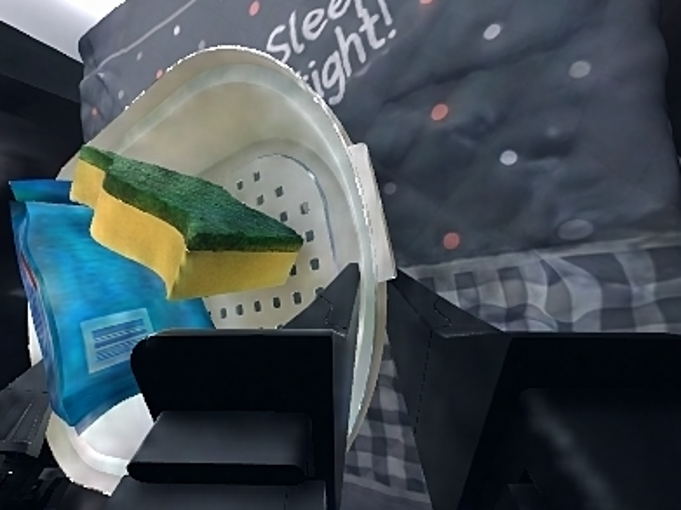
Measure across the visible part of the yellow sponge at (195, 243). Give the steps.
Real size ≈ 12.0 cm
Edges: (70, 193), (286, 280)
Size in the image = √((286 − 70)² + (280 − 193)²) = 233 px
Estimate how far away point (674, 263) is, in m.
0.112
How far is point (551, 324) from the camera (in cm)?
12.9
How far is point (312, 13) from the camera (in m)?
0.193
